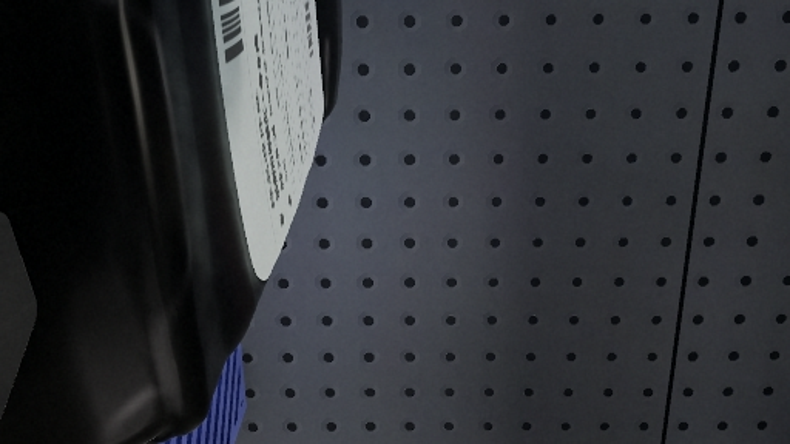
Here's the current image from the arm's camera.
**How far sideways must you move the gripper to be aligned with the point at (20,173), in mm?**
left 52 millimeters

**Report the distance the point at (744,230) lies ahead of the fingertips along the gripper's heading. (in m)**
0.281 meters

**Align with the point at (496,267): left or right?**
right

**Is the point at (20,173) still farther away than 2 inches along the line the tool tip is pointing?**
no

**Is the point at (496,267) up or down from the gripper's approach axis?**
down

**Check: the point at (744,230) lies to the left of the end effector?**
no

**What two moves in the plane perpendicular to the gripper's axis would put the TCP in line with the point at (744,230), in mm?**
right 201 millimeters / down 173 millimeters

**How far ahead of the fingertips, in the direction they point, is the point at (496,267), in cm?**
27.7 centimeters

